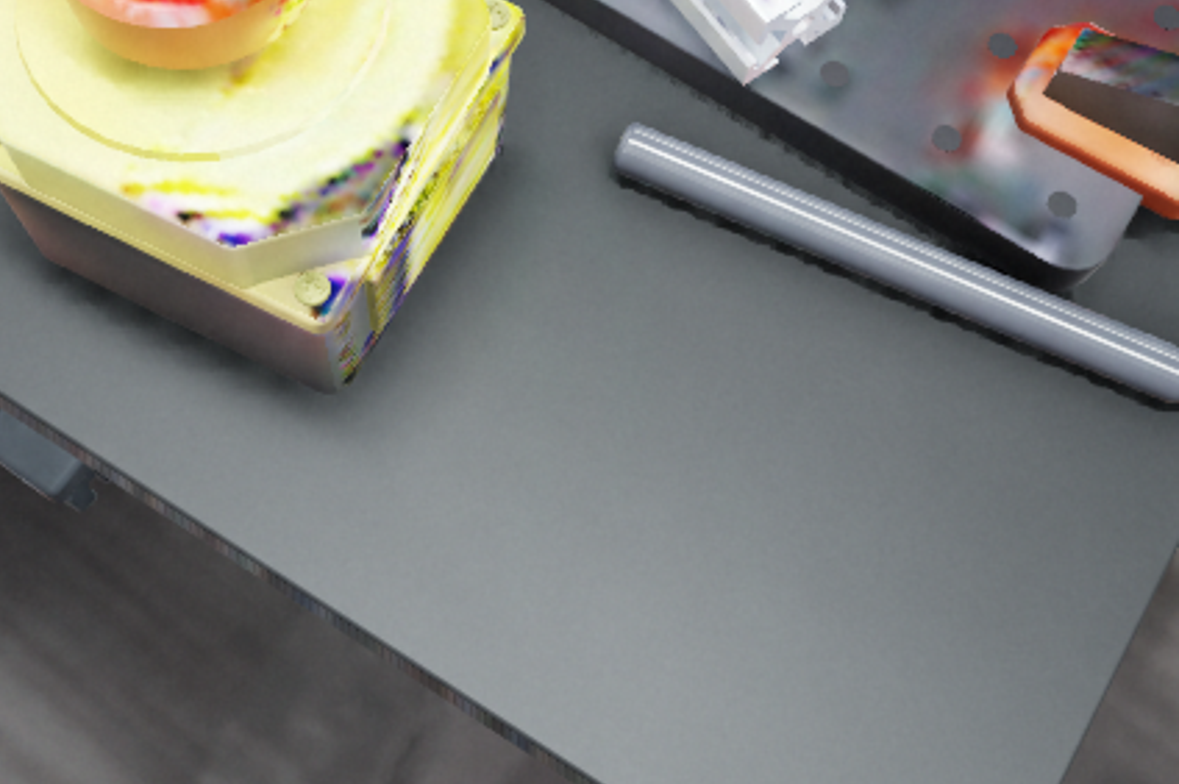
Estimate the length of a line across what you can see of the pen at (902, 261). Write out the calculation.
True size ≈ 1.1 cm
Edge pixels: (892, 286), (913, 236)
Apparent size = √((913 − 892)² + (286 − 236)²) = 54 px
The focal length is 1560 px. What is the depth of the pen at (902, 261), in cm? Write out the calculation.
Distance = focal length × true size / apparent size = 1560 × 1.1 / 54 = 31.8 cm
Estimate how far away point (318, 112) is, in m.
0.246
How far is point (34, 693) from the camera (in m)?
1.160
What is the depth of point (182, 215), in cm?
24.2
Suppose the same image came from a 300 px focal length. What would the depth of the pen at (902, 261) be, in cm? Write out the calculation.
Distance = focal length × true size / apparent size = 300 × 1.1 / 54 = 6.1 cm
